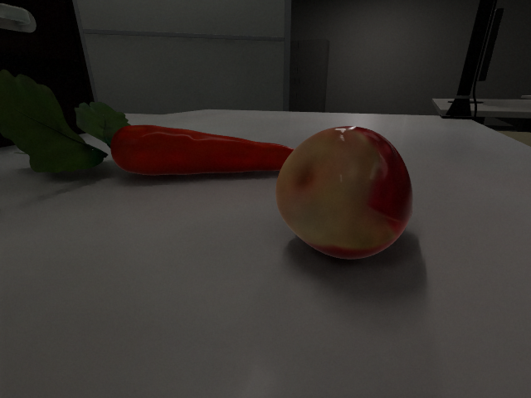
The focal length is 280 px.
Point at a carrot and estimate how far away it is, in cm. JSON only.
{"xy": [158, 148], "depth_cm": 23.0}
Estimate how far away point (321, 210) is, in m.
0.105
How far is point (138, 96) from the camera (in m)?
1.316
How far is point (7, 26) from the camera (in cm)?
37.0
